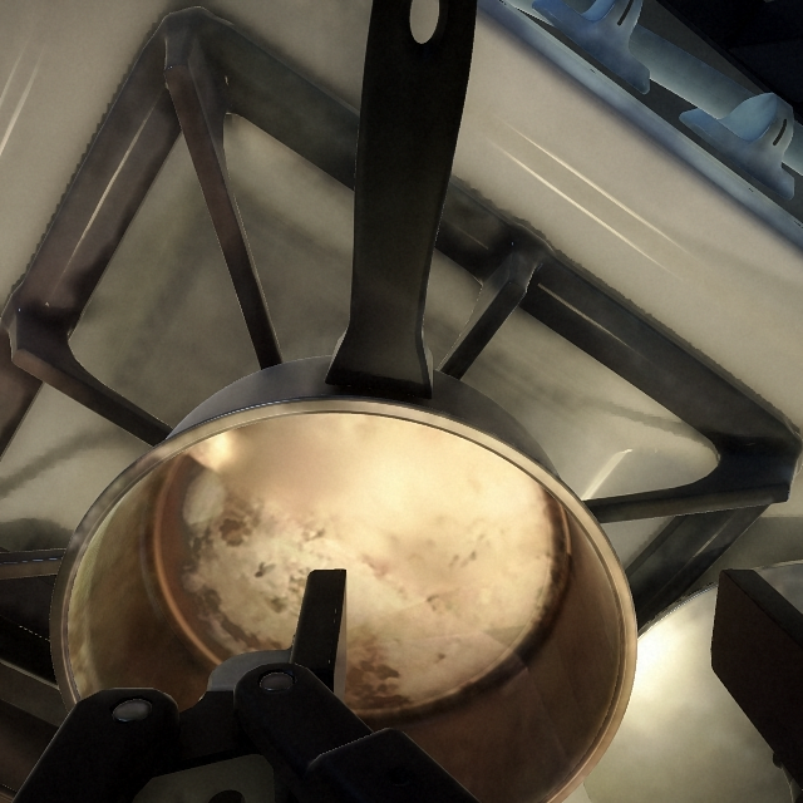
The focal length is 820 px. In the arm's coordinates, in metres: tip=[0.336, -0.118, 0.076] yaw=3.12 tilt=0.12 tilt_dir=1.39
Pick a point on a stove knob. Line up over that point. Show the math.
Stove knob: at (747, 129)
Going straight down, the gripper lands at: (478, 420)
Gap right in the image ≈ 0.107 m
Gap up in the image ≈ 0.086 m
Image right, in the arm's axes = (cos(yaw), sin(yaw)) = (cos(3.12), sin(3.12)) = (-1.000, 0.022)
Image up, in the arm's axes = (-sin(yaw), cos(yaw)) = (-0.022, -1.000)
Move = gap right × image right + gap up × image up = 0.107 × (-1.000, 0.022) + 0.086 × (-0.022, -1.000) = (-0.109, -0.084) m
Target = tip + move = (0.336, -0.118) + (-0.109, -0.084) = (0.227, -0.202) m
Length of the move = √((-0.109)² + (-0.084)²) = 0.138 m
Lined up before the move (within 0.02 m)? 0.138 ≥ 0.02, so no
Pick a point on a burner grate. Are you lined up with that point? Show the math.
Burner grate: at (175, 98)
Going straight down, the gripper lands at: (478, 420)
Gap right in the image ≈ -0.088 m
Gap up in the image ≈ 0.093 m
Image right, in the arm's axes = (cos(yaw), sin(yaw)) = (cos(3.12), sin(3.12)) = (-1.000, 0.022)
Image up, in the arm's axes = (-sin(yaw), cos(yaw)) = (-0.022, -1.000)
Move = gap right × image right + gap up × image up = -0.088 × (-1.000, 0.022) + 0.093 × (-0.022, -1.000) = (0.086, -0.095) m
Target = tip + move = (0.336, -0.118) + (0.086, -0.095) = (0.422, -0.213) m
Length of the move = √(0.086² + (-0.095)²) = 0.128 m
Lined up (within 0.02 m)? 0.128 ≥ 0.02, so no
